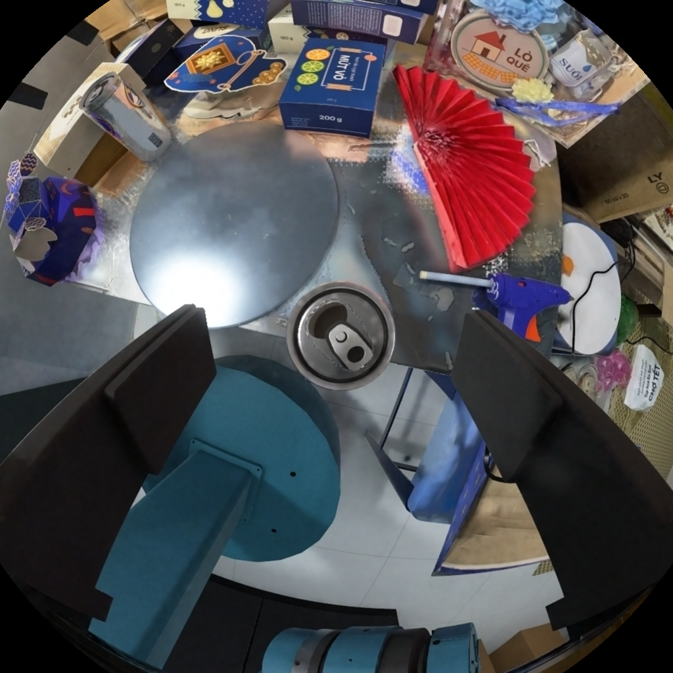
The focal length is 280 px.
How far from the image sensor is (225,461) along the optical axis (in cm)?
53.8

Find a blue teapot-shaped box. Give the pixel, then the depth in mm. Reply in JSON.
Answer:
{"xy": [234, 60], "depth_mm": 199}

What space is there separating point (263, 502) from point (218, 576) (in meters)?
0.869

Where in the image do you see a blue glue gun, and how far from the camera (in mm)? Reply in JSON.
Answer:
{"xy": [523, 297], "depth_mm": 226}

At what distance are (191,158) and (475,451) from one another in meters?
0.583

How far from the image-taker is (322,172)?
251mm

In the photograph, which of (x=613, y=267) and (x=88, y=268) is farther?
(x=613, y=267)

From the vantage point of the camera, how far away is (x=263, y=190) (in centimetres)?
25.2

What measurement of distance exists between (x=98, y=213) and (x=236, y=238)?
239 mm

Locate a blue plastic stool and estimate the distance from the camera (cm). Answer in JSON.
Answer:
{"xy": [455, 451], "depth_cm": 39.5}

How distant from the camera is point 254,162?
0.824 ft

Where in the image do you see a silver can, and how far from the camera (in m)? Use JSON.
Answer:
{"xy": [320, 343], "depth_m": 0.132}

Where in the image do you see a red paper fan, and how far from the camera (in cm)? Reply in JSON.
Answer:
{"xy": [457, 150], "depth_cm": 23.6}

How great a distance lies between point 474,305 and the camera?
25.9 cm

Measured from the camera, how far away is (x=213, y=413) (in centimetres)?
54.9

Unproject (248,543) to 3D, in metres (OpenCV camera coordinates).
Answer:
(-0.227, 0.535, 0.562)

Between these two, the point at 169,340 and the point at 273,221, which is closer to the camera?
the point at 169,340

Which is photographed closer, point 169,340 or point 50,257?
point 169,340

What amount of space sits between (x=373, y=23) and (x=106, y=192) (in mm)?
402

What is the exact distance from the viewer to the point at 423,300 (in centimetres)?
26.0

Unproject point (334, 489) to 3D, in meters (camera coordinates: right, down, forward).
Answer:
(-0.005, 0.336, 0.552)

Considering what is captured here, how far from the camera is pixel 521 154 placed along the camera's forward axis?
0.772 ft
